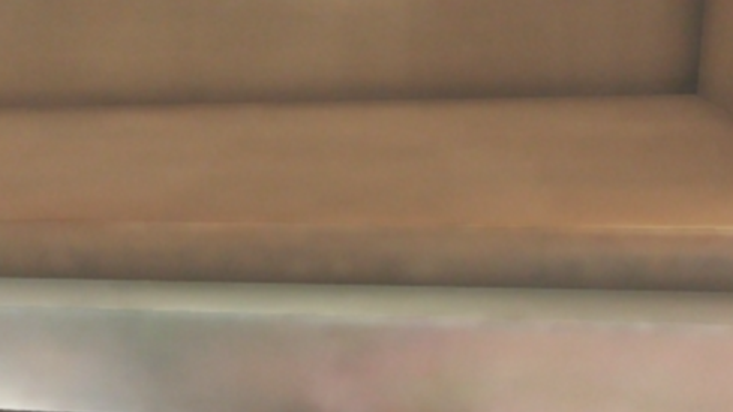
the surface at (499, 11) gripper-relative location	40 mm to the right, then 73 mm up, then 70 mm forward
